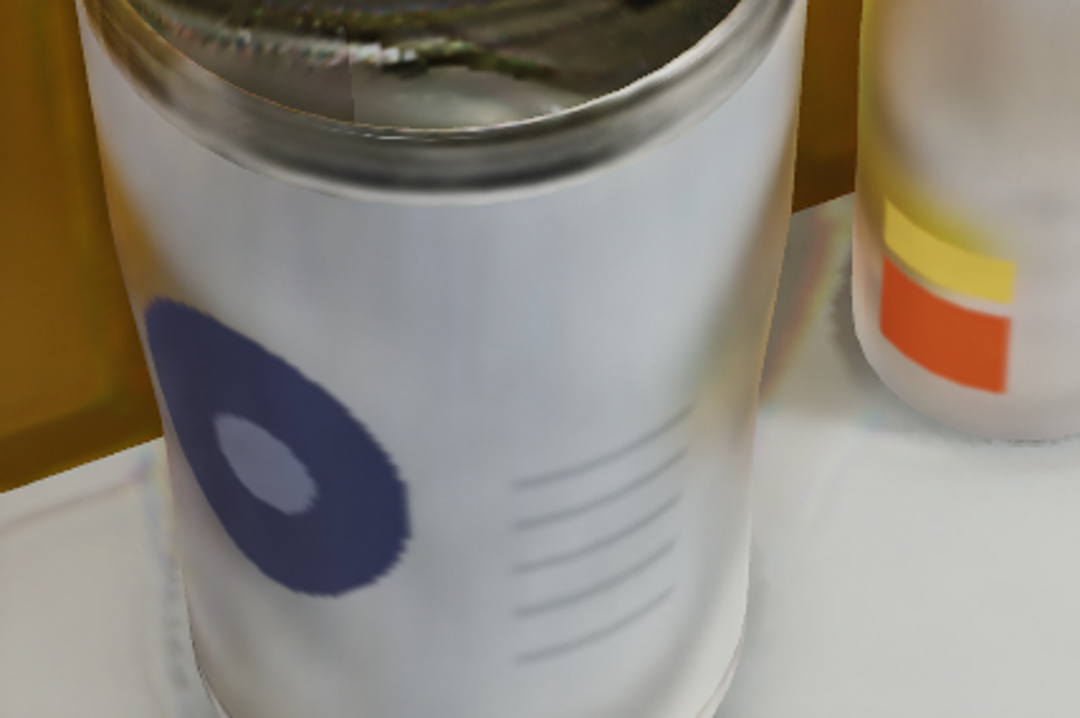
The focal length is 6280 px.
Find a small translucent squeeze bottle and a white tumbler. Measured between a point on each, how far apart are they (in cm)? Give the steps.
Small translucent squeeze bottle: at (1068, 211), depth: about 87.3 cm
White tumbler: at (405, 84), depth: about 86.1 cm
Offset across the image: about 9.3 cm
Depth offset = 87.3 - 86.1 = 1.2 cm
Total distance = sqrt(offset across the image^2 + depth offset^2) = sqrt(9.3^2 + 1.2^2) = 9.4 cm
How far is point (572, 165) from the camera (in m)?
0.75
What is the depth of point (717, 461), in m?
0.83
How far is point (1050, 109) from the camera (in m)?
0.86
